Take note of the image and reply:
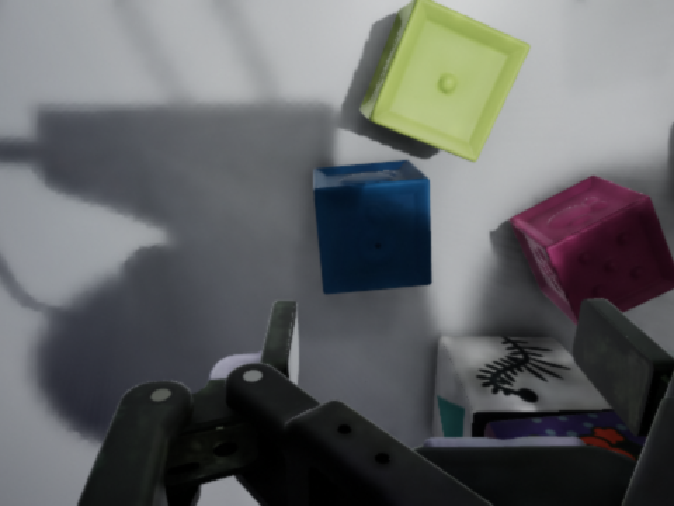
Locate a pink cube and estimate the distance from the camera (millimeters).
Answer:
(565, 242), 254 millimeters

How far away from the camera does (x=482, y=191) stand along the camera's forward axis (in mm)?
298

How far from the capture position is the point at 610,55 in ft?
0.909

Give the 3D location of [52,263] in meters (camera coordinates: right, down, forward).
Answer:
(-0.166, 0.006, 0.300)

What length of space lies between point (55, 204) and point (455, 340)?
246mm

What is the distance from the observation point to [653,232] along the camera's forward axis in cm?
25.5

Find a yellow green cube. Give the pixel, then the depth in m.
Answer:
(473, 63), 0.227 m

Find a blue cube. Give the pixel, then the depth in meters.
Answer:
(354, 255), 0.253 meters

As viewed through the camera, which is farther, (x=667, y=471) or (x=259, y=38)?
(x=259, y=38)

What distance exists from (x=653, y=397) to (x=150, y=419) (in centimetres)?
11.4

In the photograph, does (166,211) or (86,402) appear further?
(86,402)

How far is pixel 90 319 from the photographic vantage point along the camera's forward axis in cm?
31.3

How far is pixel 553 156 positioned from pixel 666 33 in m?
0.082

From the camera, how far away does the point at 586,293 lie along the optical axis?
267 millimetres

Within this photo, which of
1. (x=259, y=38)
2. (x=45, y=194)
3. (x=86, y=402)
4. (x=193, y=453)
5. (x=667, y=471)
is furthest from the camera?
(x=86, y=402)

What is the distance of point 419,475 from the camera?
8.0 cm

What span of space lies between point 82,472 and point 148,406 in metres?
0.308

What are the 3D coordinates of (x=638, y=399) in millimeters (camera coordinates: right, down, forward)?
(74, 36, 128)

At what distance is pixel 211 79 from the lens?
0.889 feet

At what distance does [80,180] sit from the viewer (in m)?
0.285
